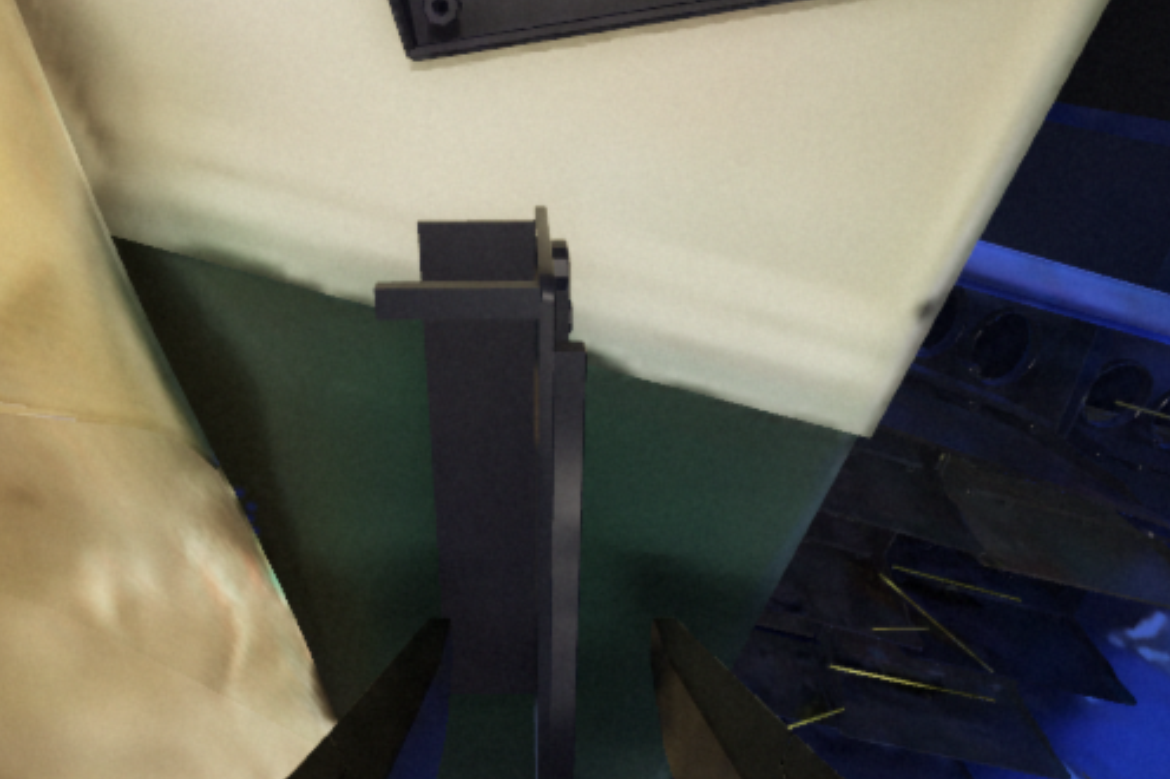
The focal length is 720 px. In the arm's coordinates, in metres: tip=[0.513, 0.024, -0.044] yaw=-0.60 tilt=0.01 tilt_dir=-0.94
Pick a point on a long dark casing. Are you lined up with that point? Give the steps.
Long dark casing: pixel (529, 430)
Where the gripper would land: (544, 480)
Error right in the image ≈ -0.004 m
Error up in the image ≈ 0.016 m
Image right, in the arm's axes = (cos(yaw), sin(yaw)) = (cos(-0.60), sin(-0.60)) = (0.825, -0.565)
Image up, in the arm's axes = (-sin(yaw), cos(yaw)) = (0.565, 0.825)
Move = error right × image right + error up × image up = -0.004 × (0.825, -0.565) + 0.016 × (0.565, 0.825) = (0.006, 0.015) m
Goal = tip + move = (0.513, 0.024) + (0.006, 0.015) = (0.519, 0.039) m
Distance to move = √(0.006² + 0.015²) = 0.016 m
Lined up (within 0.02 m)? 0.016 < 0.02, so yes
